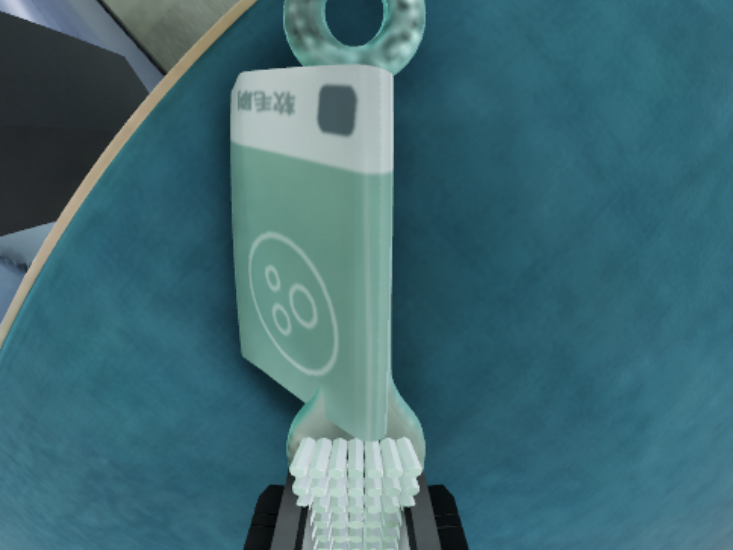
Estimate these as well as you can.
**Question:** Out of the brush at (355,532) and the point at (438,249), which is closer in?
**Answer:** In this photo, of the brush at (355,532) and the point at (438,249), the one closer to the camera is the brush at (355,532).

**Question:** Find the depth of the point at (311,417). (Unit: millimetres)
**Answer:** Judging by eye, the point at (311,417) is 89 mm from the camera.

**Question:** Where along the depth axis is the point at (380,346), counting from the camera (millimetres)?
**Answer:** The distance from the camera to the point at (380,346) is 75 mm.

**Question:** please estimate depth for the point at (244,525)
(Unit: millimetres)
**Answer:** Relative to the camera, the point at (244,525) sits at a depth of 142 mm.

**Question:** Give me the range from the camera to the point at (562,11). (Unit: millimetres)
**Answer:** Along the camera's viewing axis, the point at (562,11) is 90 mm out.

